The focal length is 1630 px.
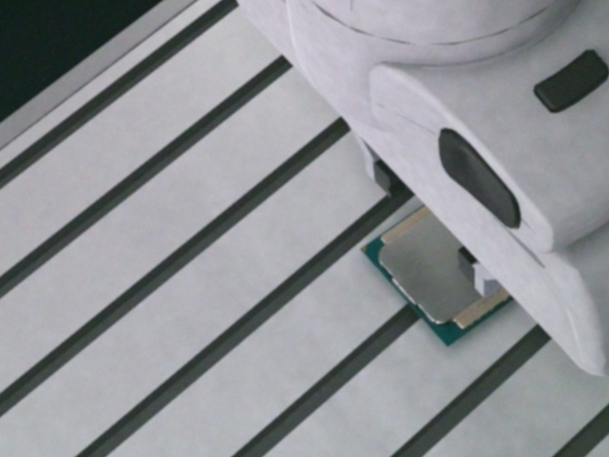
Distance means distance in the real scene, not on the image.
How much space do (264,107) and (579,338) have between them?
0.227m

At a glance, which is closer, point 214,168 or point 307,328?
point 307,328

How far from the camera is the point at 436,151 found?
0.452m

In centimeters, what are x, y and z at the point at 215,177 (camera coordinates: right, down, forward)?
(-3.5, -2.0, 65.3)

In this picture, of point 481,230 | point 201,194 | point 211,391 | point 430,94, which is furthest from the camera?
point 201,194

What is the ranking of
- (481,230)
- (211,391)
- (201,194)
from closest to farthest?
(481,230) → (211,391) → (201,194)

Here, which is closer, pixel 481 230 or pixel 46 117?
pixel 481 230

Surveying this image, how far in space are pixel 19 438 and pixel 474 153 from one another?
0.811 ft

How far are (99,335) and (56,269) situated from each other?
3.2 centimetres

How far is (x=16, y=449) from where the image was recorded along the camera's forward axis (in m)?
0.601

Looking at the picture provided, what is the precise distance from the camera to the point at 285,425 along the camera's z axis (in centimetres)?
60.5

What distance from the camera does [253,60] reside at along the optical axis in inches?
26.78

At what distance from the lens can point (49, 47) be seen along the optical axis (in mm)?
1686

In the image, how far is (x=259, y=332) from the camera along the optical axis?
61.6 cm

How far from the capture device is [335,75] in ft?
1.503

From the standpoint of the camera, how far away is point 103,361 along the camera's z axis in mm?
616

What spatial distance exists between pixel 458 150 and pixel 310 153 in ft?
0.744

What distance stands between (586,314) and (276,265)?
192 mm

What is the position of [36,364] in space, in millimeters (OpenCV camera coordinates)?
(-101, 52, 619)

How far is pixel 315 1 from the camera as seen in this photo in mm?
435

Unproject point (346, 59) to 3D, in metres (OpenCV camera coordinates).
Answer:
(0.012, -0.046, 0.447)

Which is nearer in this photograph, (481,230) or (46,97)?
(481,230)

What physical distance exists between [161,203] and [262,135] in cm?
5.0
